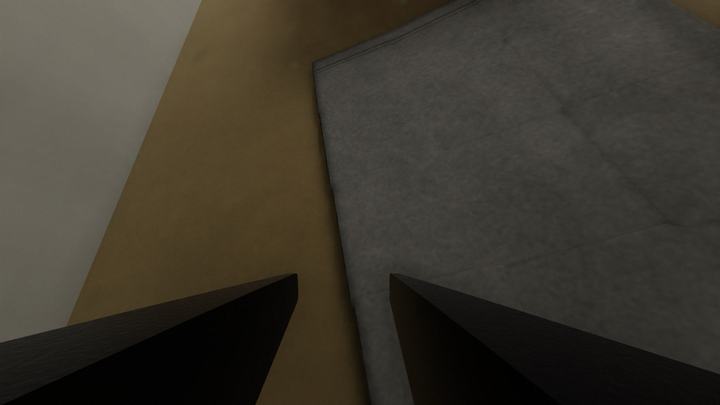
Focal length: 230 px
(1) Camera distance of the surface at (344, 258)? No need to be exact. Reply in plain English.
Solution: The estimated depth of the surface at (344, 258) from the camera is 5 inches.
(2) Camera distance of the surface at (62, 275)? No need to be exact. Reply in plain English.
Solution: The estimated depth of the surface at (62, 275) from the camera is 10 inches.
(3) Camera distance of the surface at (347, 396)? No need to be exact. Reply in plain English.
Solution: The estimated depth of the surface at (347, 396) from the camera is 4 inches.
(4) Camera distance of the surface at (614, 29)? No need to be exact. Reply in plain English.
Solution: The estimated depth of the surface at (614, 29) from the camera is 5 inches.
(5) Camera distance of the surface at (304, 328)? No need to be exact. Reply in plain English.
Solution: The estimated depth of the surface at (304, 328) from the camera is 5 inches.
(6) Camera distance of the surface at (607, 311)? No need to be exact. Reply in plain English.
Solution: The estimated depth of the surface at (607, 311) from the camera is 3 inches.
(7) Find the distance between the surface at (384, 41) and the camera. No need to be exact. Reply in plain English.
Solution: The estimated depth of the surface at (384, 41) from the camera is 8 inches.
(8) distance the surface at (344, 258) and the surface at (384, 41)
No need to be exact. Reply in plain English.
Solution: Taking depth into account, the surface at (344, 258) and the surface at (384, 41) are 7 inches apart.
